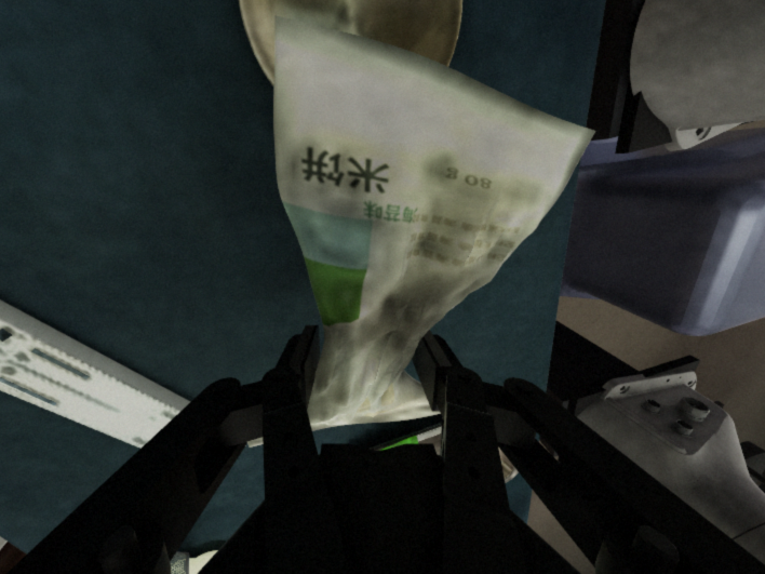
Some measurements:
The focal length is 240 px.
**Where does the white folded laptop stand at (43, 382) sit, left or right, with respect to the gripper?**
left

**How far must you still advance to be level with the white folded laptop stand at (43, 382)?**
approximately 5.5 cm

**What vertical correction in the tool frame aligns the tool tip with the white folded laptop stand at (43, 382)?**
down by 7.1 cm

